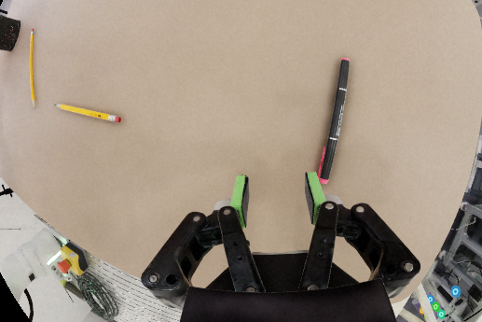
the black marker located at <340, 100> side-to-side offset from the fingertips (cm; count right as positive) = 6.5
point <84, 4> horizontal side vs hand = left
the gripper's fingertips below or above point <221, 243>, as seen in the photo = above
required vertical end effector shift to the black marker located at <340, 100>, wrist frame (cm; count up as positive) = 5.5
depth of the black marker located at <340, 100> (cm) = 19.6
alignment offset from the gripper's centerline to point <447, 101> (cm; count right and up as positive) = (24.0, 6.3)
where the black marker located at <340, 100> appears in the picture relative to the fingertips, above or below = above
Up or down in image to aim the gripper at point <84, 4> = up
